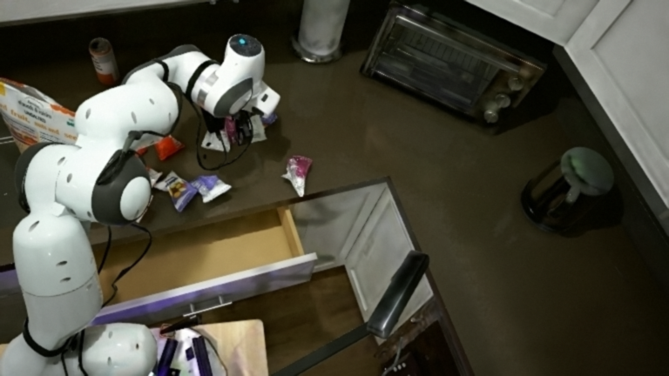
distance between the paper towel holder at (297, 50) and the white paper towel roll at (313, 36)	0.10 metres
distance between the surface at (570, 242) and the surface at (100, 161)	1.29 metres
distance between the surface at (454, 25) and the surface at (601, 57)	0.42 metres
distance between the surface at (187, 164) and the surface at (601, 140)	1.20 metres
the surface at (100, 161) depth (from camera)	0.83 metres
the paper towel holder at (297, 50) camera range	1.73 metres
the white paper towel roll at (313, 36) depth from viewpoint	1.65 metres
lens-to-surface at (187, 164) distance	1.50 metres
